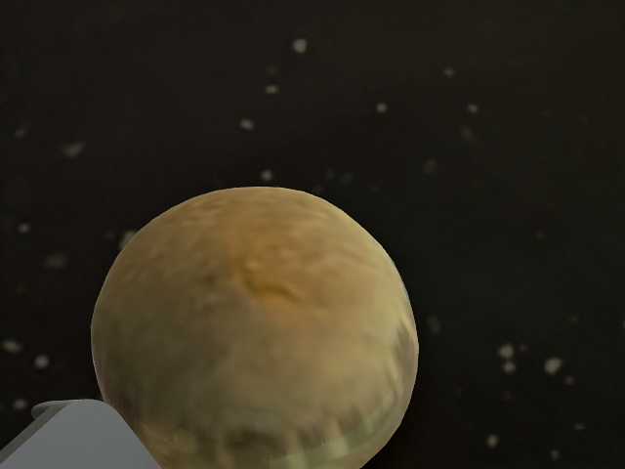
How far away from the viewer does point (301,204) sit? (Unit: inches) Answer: ~19.3 inches
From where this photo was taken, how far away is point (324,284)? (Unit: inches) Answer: ~18.5 inches
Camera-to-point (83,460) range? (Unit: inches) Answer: ~10.8 inches
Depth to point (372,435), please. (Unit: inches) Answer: ~18.7 inches
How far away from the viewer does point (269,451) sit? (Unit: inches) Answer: ~18.3 inches
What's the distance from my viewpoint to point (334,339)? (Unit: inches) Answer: ~18.4 inches
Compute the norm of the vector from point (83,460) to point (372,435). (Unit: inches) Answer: ~8.1 inches
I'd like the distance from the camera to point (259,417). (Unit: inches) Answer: ~18.2 inches
